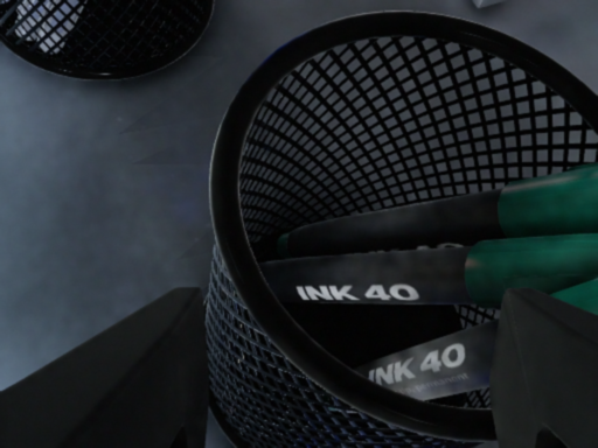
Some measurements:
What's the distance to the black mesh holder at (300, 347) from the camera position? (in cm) 10.9
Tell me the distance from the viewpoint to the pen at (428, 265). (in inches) 5.9
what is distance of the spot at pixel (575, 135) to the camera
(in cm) 27.0
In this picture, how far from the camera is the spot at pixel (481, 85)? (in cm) 27.3
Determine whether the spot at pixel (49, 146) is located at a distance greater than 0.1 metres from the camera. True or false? true
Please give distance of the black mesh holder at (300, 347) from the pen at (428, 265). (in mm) 50
